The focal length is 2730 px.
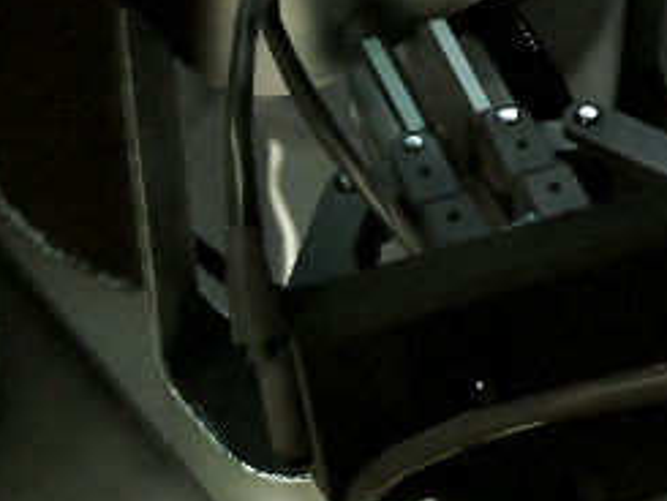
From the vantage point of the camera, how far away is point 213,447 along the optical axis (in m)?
0.838

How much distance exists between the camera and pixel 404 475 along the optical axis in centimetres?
48.5

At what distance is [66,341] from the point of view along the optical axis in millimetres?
921

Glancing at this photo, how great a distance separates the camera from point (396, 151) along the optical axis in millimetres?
649

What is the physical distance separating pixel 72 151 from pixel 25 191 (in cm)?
6.9

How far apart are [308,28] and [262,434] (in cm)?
20.4

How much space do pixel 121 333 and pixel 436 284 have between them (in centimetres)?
37.9

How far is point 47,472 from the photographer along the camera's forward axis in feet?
2.920

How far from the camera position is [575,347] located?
1.654 feet

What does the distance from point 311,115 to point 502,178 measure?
102 millimetres

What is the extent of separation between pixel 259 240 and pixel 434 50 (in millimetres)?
195

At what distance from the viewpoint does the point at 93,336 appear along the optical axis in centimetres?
89.5

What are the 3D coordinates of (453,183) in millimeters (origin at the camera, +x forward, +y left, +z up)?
(640, -28, 16)

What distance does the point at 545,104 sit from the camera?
2.364 ft

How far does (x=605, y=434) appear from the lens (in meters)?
0.514

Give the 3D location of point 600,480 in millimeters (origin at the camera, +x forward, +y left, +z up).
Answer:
(525, -51, -44)

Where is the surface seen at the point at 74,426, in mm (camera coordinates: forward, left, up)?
(901, 85, -58)
